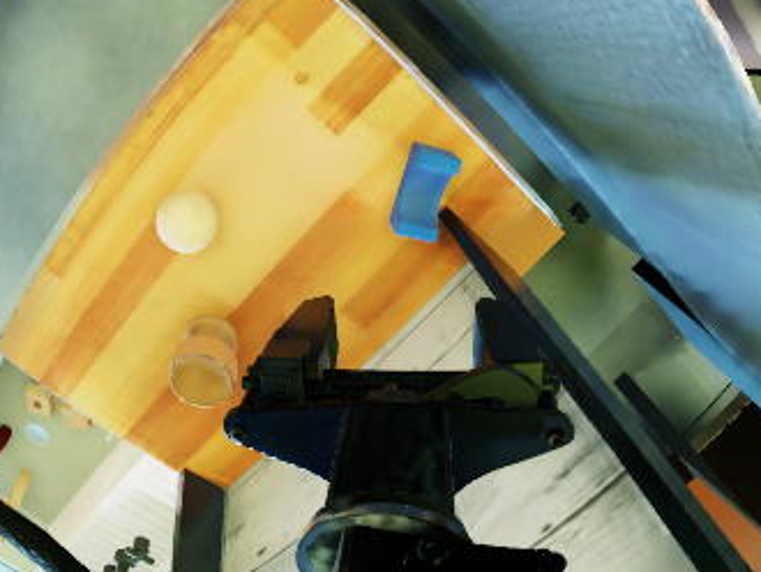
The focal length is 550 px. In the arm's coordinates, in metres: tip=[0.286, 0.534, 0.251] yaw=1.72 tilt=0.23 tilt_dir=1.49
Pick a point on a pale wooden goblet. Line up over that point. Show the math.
Pale wooden goblet: pixel (206, 344)
Spot straight below the gripper: (355, 184)
Error right in the image ≈ -0.113 m
Error up in the image ≈ -0.092 m
Image right, in the arm's axes = (cos(yaw), sin(yaw)) = (cos(1.72), sin(1.72)) = (-0.149, 0.989)
Image up, in the arm's axes = (-sin(yaw), cos(yaw)) = (-0.989, -0.149)
Move = error right × image right + error up × image up = -0.113 × (-0.149, 0.989) + (-0.092) × (-0.989, -0.149) = (0.108, -0.098) m
Goal = tip + move = (0.286, 0.534) + (0.108, -0.098) = (0.394, 0.436) m
Length of the move = √(0.108² + (-0.098)²) = 0.146 m
Already lined up (within 0.02 m)? 0.146 ≥ 0.02, so no
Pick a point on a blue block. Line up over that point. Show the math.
Blue block: pixel (418, 171)
Spot straight below the gripper: (355, 184)
Error right in the image ≈ 0.042 m
Error up in the image ≈ 0.011 m
Image right, in the arm's axes = (cos(yaw), sin(yaw)) = (cos(1.72), sin(1.72)) = (-0.149, 0.989)
Image up, in the arm's axes = (-sin(yaw), cos(yaw)) = (-0.989, -0.149)
Move = error right × image right + error up × image up = 0.042 × (-0.149, 0.989) + 0.011 × (-0.989, -0.149) = (-0.017, 0.040) m
Goal = tip + move = (0.286, 0.534) + (-0.017, 0.040) = (0.269, 0.574) m
Length of the move = √((-0.017)² + 0.040²) = 0.043 m
Already lined up (within 0.02 m)? 0.043 ≥ 0.02, so no
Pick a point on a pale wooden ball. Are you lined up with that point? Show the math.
Pale wooden ball: pixel (174, 222)
Spot straight below the gripper: (355, 184)
Error right in the image ≈ -0.120 m
Error up in the image ≈ -0.003 m
Image right, in the arm's axes = (cos(yaw), sin(yaw)) = (cos(1.72), sin(1.72)) = (-0.149, 0.989)
Image up, in the arm's axes = (-sin(yaw), cos(yaw)) = (-0.989, -0.149)
Move = error right × image right + error up × image up = -0.120 × (-0.149, 0.989) + (-0.003) × (-0.989, -0.149) = (0.021, -0.118) m
Goal = tip + move = (0.286, 0.534) + (0.021, -0.118) = (0.307, 0.416) m
Length of the move = √(0.021² + (-0.118)²) = 0.120 m
Lined up (within 0.02 m)? 0.120 ≥ 0.02, so no
